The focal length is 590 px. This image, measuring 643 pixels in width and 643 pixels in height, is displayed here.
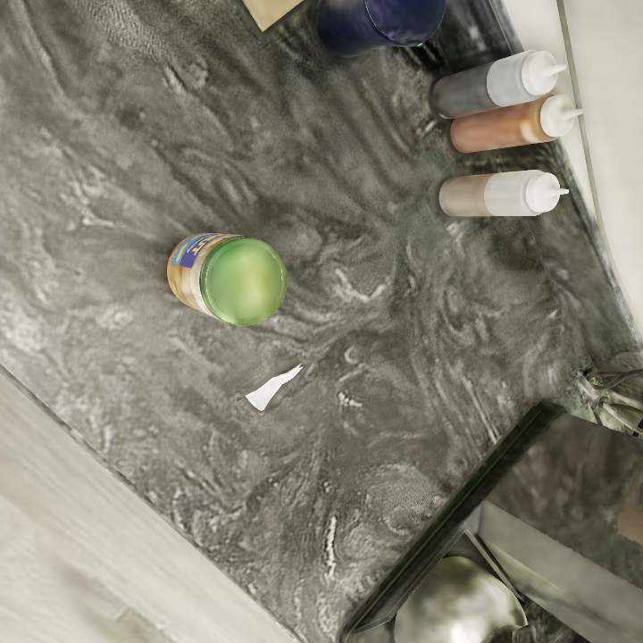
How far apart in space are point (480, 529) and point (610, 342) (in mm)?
334

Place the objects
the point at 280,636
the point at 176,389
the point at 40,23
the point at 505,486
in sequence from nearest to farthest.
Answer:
the point at 40,23 → the point at 176,389 → the point at 505,486 → the point at 280,636

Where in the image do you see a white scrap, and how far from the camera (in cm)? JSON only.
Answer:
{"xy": [268, 388], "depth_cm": 67.1}

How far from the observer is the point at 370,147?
689 mm

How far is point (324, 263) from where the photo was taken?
0.683m

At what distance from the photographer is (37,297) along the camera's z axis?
545 millimetres

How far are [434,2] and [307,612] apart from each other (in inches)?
28.14

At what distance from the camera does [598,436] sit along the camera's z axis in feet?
2.577

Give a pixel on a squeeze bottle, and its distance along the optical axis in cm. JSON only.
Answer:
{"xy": [487, 194], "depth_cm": 67.0}

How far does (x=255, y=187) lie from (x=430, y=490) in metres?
0.474

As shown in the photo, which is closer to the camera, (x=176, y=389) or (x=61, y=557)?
(x=176, y=389)

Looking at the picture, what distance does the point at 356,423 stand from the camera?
0.739 meters

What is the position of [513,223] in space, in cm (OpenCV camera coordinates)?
(26.5, -13.5, 81.5)

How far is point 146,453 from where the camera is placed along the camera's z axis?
61.6 cm

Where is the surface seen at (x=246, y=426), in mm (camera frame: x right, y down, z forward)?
(-84, 119, 667)

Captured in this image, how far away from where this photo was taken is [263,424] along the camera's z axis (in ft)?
2.221

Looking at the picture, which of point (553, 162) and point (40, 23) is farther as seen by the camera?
point (553, 162)

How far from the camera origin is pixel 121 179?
1.852ft

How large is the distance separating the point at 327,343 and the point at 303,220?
147 millimetres
